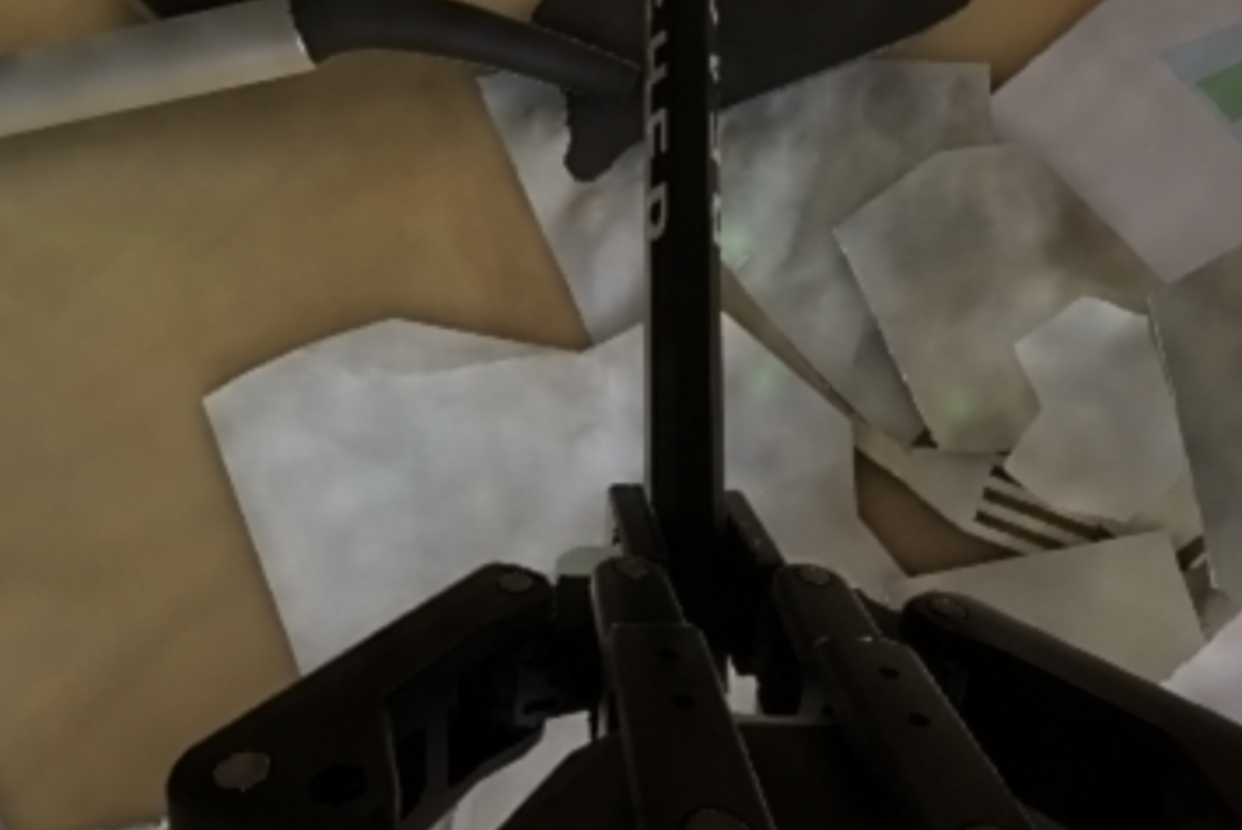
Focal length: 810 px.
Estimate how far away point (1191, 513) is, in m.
0.216
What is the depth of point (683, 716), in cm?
8.5
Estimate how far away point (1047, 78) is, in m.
0.254
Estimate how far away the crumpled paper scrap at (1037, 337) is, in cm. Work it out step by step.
Physical size ≈ 11.8 cm
Edge pixels: (948, 150), (1132, 535)
Apparent size = √((1132 - 948)² + (535 - 150)²) = 427 px
Distance = focal length · physical size / apparent size = 810 · 11.8 / 427 = 22.4 cm
